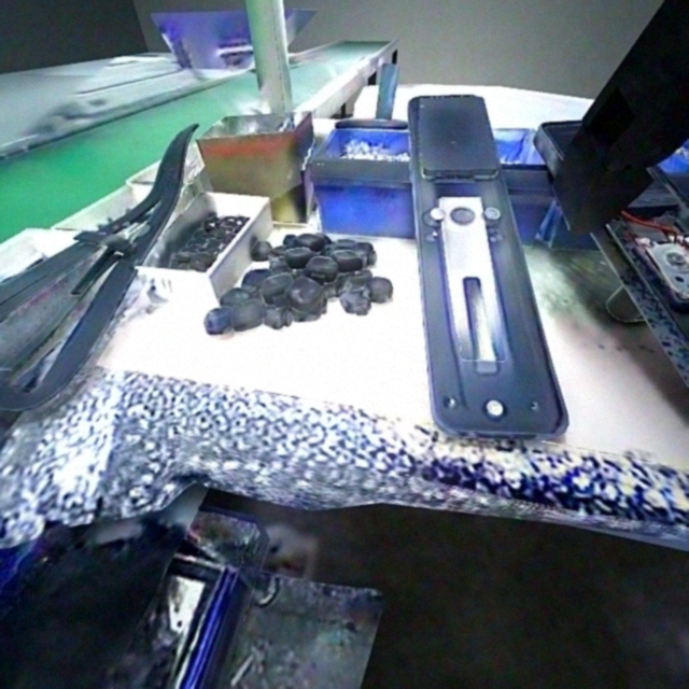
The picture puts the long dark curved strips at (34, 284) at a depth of two hundred fifty millimetres.
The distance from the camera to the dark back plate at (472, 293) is two hundred forty-nine millimetres.
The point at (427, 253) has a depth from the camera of two hundred seventy millimetres.
